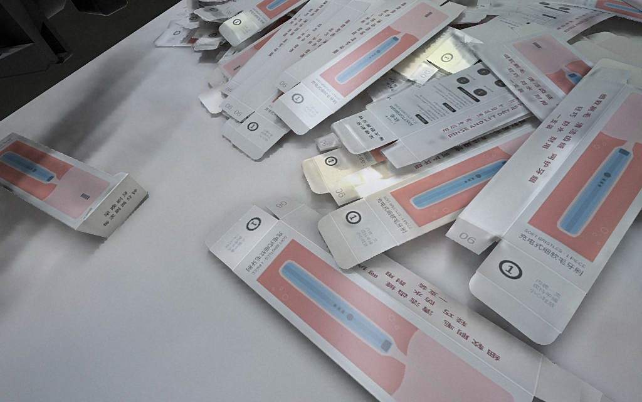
line length the folded box seen at (75,181) to the loose flat carton seen at (545,260) ... 13.4 in
camera proximity point (37,184) vs point (585,277) ... point (585,277)
Euclidean distance point (37,184) to point (585,277) ... 15.5 in
estimated depth of the folded box seen at (75,181) ... 10.0 in
